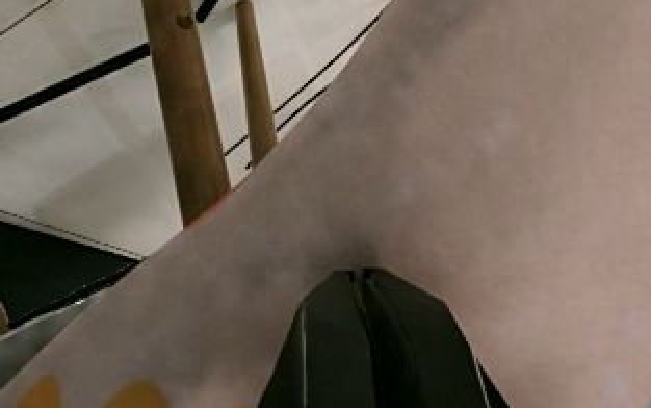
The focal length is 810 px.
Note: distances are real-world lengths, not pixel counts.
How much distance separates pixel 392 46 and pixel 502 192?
1.06 inches

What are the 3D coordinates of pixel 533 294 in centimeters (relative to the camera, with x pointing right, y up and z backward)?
(2.8, -1.2, -11.4)

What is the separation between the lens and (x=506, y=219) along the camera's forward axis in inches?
4.50

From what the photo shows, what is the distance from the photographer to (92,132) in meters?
0.89

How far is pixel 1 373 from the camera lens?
0.25 m

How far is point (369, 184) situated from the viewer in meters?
0.12

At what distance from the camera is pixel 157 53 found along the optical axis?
40.8 cm

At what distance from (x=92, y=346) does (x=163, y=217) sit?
1.06 m

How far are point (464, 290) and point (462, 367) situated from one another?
3.1 centimetres

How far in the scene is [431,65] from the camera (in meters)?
0.12

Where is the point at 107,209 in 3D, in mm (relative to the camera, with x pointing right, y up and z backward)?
(-295, -7, -1074)

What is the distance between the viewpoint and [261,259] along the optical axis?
4.83 inches

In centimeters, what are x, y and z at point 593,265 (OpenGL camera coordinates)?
(3.7, -0.8, -11.4)

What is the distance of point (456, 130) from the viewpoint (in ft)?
0.38

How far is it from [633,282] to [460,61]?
39mm

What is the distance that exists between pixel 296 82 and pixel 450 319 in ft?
2.98

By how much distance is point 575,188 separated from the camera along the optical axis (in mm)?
114

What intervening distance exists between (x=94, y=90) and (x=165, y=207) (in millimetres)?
344
